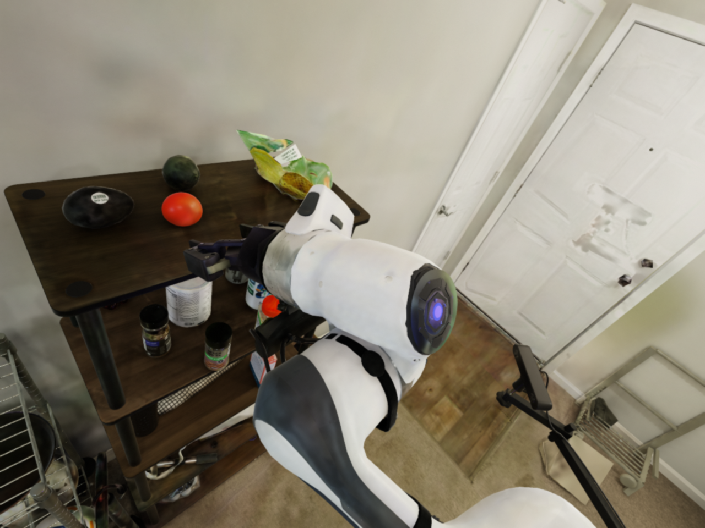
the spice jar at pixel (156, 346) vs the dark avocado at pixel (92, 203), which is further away the spice jar
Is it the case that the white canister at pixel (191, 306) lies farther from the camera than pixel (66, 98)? yes
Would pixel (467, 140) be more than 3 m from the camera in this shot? no
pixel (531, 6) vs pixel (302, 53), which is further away pixel (531, 6)
